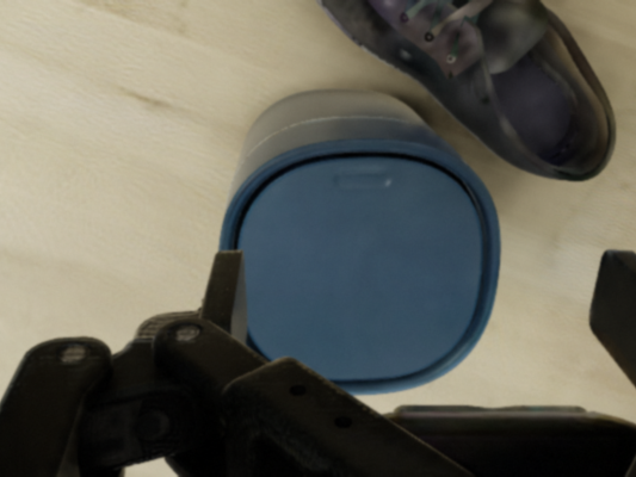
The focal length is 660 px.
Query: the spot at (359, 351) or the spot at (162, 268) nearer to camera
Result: From the camera's viewpoint, the closer of the spot at (359, 351) and the spot at (162, 268) is the spot at (359, 351).
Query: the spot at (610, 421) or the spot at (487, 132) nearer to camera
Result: From the camera's viewpoint, the closer of the spot at (610, 421) and the spot at (487, 132) is the spot at (610, 421).
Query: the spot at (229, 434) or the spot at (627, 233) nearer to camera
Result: From the camera's viewpoint, the closer of the spot at (229, 434) and the spot at (627, 233) is the spot at (229, 434).
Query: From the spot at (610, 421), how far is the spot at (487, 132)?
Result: The spot at (610, 421) and the spot at (487, 132) sit about 29.6 centimetres from each other.
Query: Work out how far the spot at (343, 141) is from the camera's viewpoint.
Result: The spot at (343, 141) has a depth from the camera of 28.5 centimetres.
